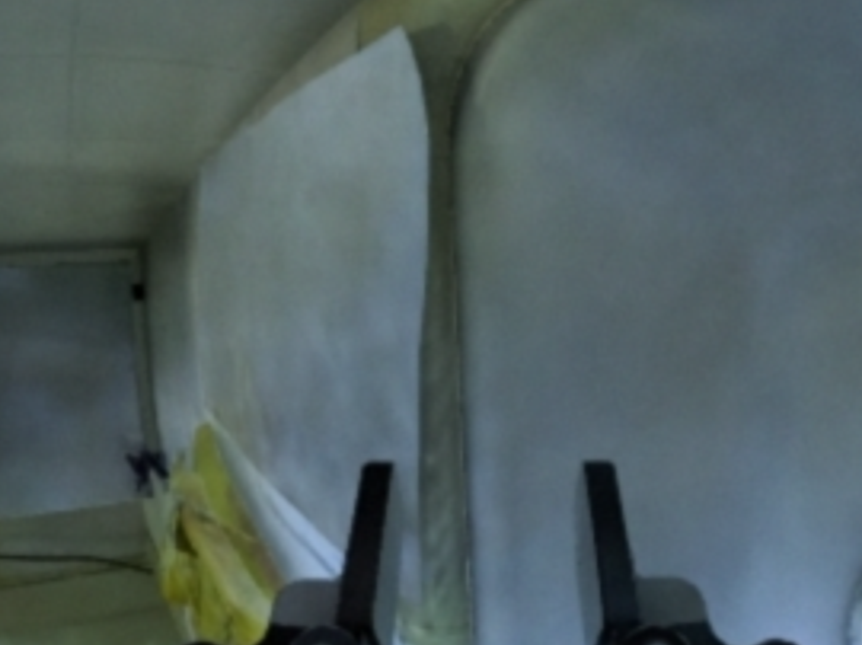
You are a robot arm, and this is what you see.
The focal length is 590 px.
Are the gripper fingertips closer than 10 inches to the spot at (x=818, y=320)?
Yes.
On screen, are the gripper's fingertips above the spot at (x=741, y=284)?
No.
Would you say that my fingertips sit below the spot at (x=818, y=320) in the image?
Yes.
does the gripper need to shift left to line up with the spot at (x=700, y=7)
No.
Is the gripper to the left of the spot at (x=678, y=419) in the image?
Yes.
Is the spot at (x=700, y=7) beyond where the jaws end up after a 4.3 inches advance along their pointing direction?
No.
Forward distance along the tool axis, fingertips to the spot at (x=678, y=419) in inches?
3.2 inches.
